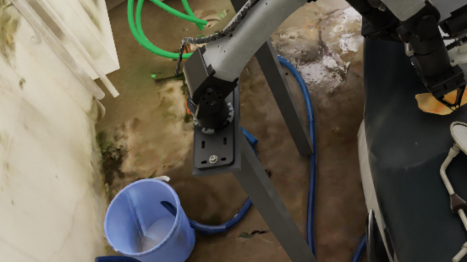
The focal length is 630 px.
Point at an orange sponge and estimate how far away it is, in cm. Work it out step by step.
Pixel: (427, 100)
Edge pixels: (415, 97), (450, 112)
Apparent size = √((450 − 415)² + (112 − 97)²) = 38 px
True size ≈ 7.3 cm
Distance = focal length × true size / apparent size = 630 × 7.3 / 38 = 121.0 cm
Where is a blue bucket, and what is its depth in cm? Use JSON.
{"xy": [144, 216], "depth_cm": 216.7}
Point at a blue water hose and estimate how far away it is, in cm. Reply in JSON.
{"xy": [117, 259], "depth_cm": 159.6}
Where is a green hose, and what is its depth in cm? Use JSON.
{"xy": [136, 35], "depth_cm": 249.3}
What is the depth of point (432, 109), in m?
1.213
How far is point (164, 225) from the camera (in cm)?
219.5
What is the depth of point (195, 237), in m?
2.132
